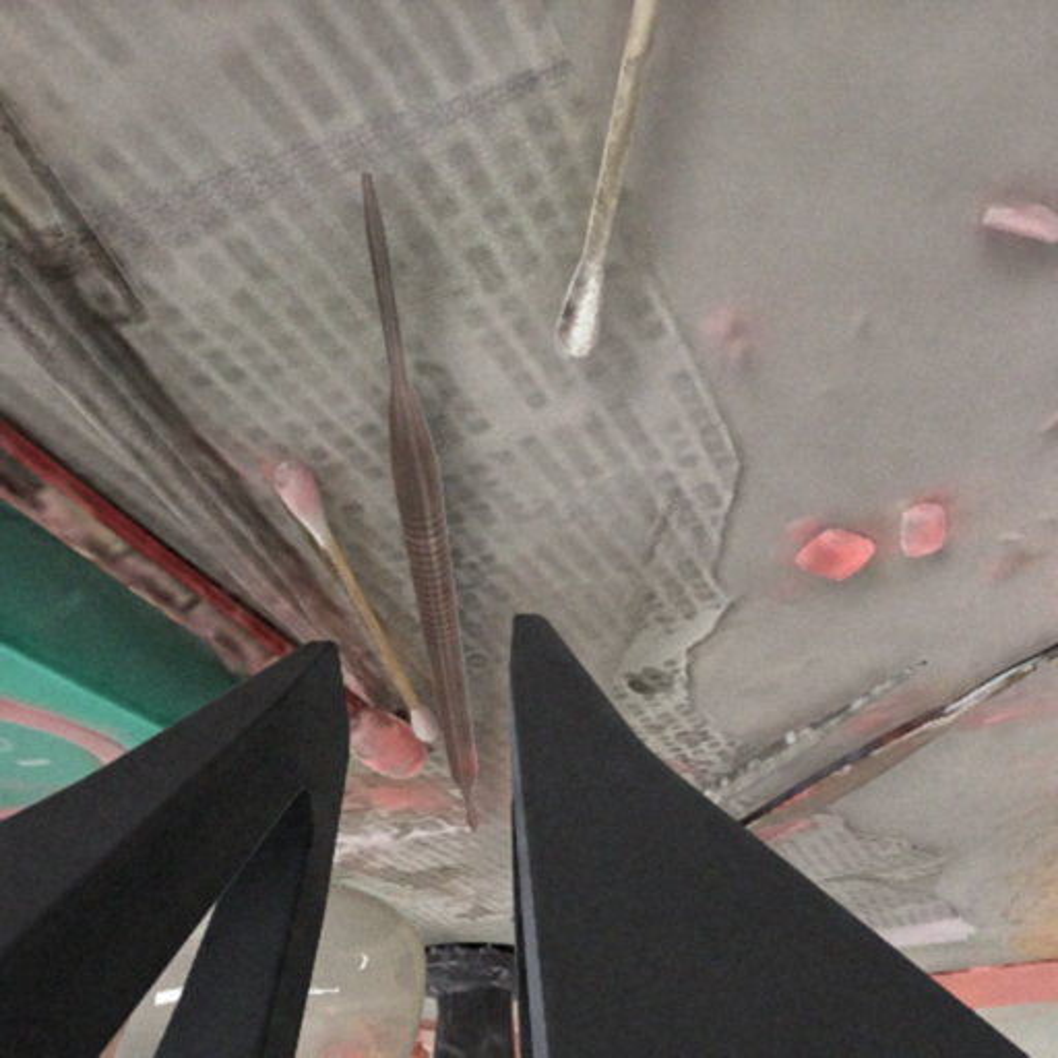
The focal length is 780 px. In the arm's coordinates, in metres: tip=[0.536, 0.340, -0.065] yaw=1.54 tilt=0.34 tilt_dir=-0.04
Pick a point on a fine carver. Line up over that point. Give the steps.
Fine carver: pixel (437, 606)
Spot straight below the gripper: (451, 464)
Gap right in the picture ≈ -0.003 m
Gap up in the picture ≈ -0.023 m
Picture right, in the arm's axes = (cos(yaw), sin(yaw)) = (cos(1.54), sin(1.54)) = (0.031, 1.000)
Picture up, in the arm's axes = (-sin(yaw), cos(yaw)) = (-1.000, 0.031)
Move = gap right × picture right + gap up × picture up = -0.003 × (0.031, 1.000) + (-0.023) × (-1.000, 0.031) = (0.023, -0.004) m
New position = tip + move = (0.536, 0.340) + (0.023, -0.004) = (0.559, 0.336) m
Distance to move = √(0.023² + (-0.004)²) = 0.023 m
Lined up before the move (within 0.02 m)? 0.023 ≥ 0.02, so no
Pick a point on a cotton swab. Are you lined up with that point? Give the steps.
Cotton swab: pixel (589, 296)
Spot straight below the gripper: (451, 464)
Gap right in the picture ≈ 0.017 m
Gap up in the picture ≈ 0.028 m
Picture right, in the arm's axes = (cos(yaw), sin(yaw)) = (cos(1.54), sin(1.54)) = (0.031, 1.000)
Picture up, in the arm's axes = (-sin(yaw), cos(yaw)) = (-1.000, 0.031)
Move = gap right × picture right + gap up × picture up = 0.017 × (0.031, 1.000) + 0.028 × (-1.000, 0.031) = (-0.027, 0.018) m
New position = tip + move = (0.536, 0.340) + (-0.027, 0.018) = (0.509, 0.358) m
Distance to move = √((-0.027)² + 0.018²) = 0.032 m
Lined up (within 0.02 m)? 0.032 ≥ 0.02, so no
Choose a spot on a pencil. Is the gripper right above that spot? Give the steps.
Pencil: pixel (46, 501)
Spot straight below the gripper: (451, 464)
Gap right in the picture ≈ -0.051 m
Gap up in the picture ≈ -0.001 m
Picture right, in the arm's axes = (cos(yaw), sin(yaw)) = (cos(1.54), sin(1.54)) = (0.031, 1.000)
Picture up, in the arm's axes = (-sin(yaw), cos(yaw)) = (-1.000, 0.031)
Move = gap right × picture right + gap up × picture up = -0.051 × (0.031, 1.000) + (-0.001) × (-1.000, 0.031) = (-0.001, -0.051) m
New position = tip + move = (0.536, 0.340) + (-0.001, -0.051) = (0.535, 0.289) m
Distance to move = √((-0.001)² + (-0.051)²) = 0.051 m
Lined up (within 0.02 m)? 0.051 ≥ 0.02, so no
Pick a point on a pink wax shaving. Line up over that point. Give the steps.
Pink wax shaving: pixel (1001, 213)
Spot straight below the gripper: (451, 464)
Gap right in the picture ≈ 0.057 m
Gap up in the picture ≈ 0.036 m
Picture right, in the arm's axes = (cos(yaw), sin(yaw)) = (cos(1.54), sin(1.54)) = (0.031, 1.000)
Picture up, in the arm's axes = (-sin(yaw), cos(yaw)) = (-1.000, 0.031)
Move = gap right × picture right + gap up × picture up = 0.057 × (0.031, 1.000) + 0.036 × (-1.000, 0.031) = (-0.034, 0.058) m
New position = tip + move = (0.536, 0.340) + (-0.034, 0.058) = (0.502, 0.398) m
Distance to move = √((-0.034)² + 0.058²) = 0.067 m
Lined up before the move (within 0.02 m)? 0.067 ≥ 0.02, so no
